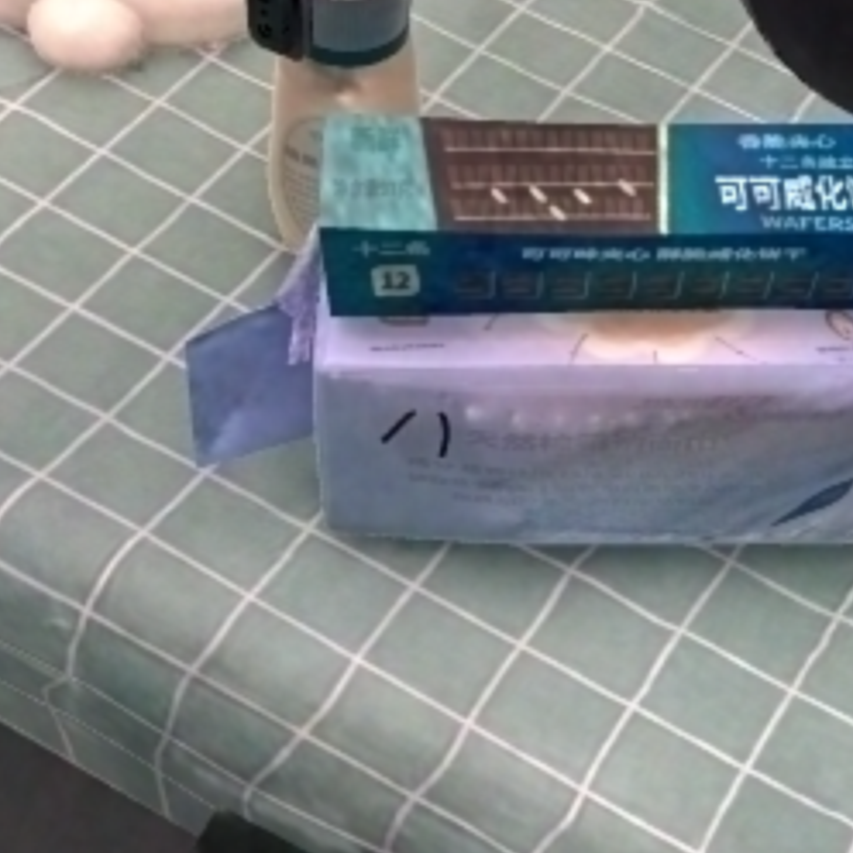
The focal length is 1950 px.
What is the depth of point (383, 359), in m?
0.669
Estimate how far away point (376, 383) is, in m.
0.670
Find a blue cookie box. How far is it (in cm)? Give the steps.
Position in the image: (844, 201)
Edges: (615, 123), (615, 308)
Apparent size = 308 − 123 = 185 px
Actual size ≈ 6.3 cm
Depth = focal length × actual size ÷ apparent size = 1950 × 6.3 ÷ 185 = 66.4 cm
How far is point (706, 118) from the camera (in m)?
0.901
